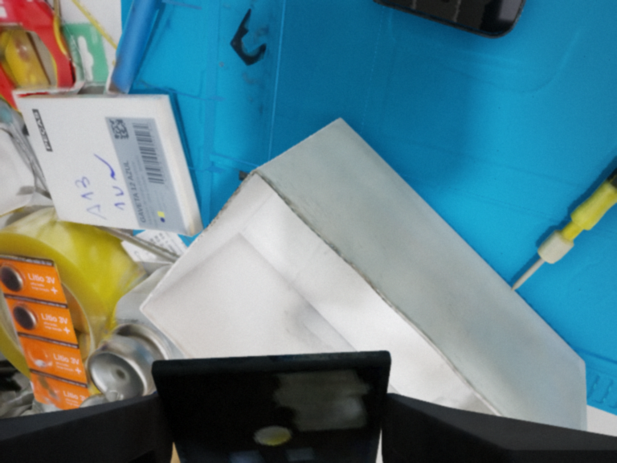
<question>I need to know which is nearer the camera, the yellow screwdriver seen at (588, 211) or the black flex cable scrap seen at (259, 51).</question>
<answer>the yellow screwdriver</answer>
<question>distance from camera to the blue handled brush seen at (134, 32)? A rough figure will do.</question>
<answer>roughly 30 cm</answer>
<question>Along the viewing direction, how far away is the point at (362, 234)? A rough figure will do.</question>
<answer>roughly 23 cm</answer>
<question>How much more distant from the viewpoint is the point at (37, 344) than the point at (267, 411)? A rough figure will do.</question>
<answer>roughly 27 cm</answer>
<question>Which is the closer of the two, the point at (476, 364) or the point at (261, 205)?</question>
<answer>the point at (476, 364)</answer>
